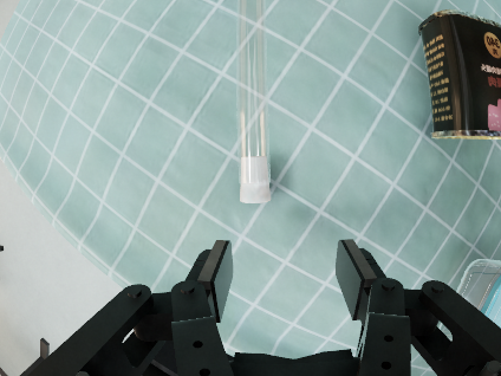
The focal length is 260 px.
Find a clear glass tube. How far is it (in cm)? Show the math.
Pixel: (249, 76)
Endpoints: (236, 60), (267, 60)
Size in the image = 267 - 236 = 31 px
True size ~ 1.9 cm
Distance = focal length * true size / size in the image = 260 * 1.9 / 31 = 15.9 cm
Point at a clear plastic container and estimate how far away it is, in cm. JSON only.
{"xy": [474, 287], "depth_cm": 16.4}
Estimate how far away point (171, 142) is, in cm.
18.5
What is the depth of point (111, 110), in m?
0.18
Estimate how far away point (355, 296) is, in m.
0.09
